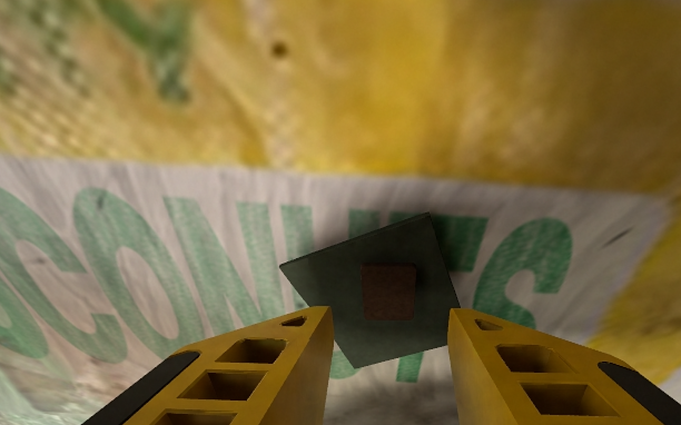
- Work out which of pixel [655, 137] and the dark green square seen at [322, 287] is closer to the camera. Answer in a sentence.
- Between pixel [655, 137] and the dark green square seen at [322, 287], the lens is nearest to pixel [655, 137].
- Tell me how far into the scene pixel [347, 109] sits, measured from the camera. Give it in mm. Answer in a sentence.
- The range from the camera to pixel [347, 109] is 78 mm.
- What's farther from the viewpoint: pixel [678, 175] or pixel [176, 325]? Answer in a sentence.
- Of pixel [678, 175] and pixel [176, 325], the more remote from the camera is pixel [176, 325].
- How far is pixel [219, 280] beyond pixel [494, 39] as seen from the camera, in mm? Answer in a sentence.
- From the viewpoint, pixel [219, 280] is farther than pixel [494, 39] by approximately 47 mm.
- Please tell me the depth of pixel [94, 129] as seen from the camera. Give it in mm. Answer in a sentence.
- From the lens, pixel [94, 129] is about 88 mm away.
